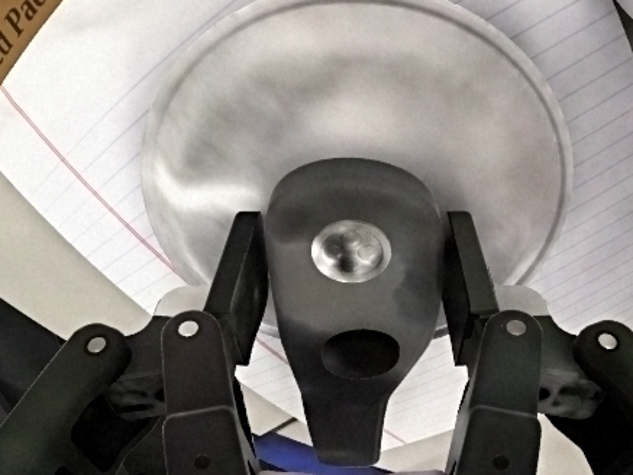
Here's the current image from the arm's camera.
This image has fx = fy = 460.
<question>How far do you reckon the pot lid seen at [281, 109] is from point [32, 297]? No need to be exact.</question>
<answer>20 cm</answer>
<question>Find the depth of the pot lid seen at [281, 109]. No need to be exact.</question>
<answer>10 cm</answer>
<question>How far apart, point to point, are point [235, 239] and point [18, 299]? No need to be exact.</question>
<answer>19 cm</answer>
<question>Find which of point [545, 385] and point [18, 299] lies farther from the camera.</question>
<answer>point [18, 299]</answer>
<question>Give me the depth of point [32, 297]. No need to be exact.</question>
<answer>22 cm</answer>
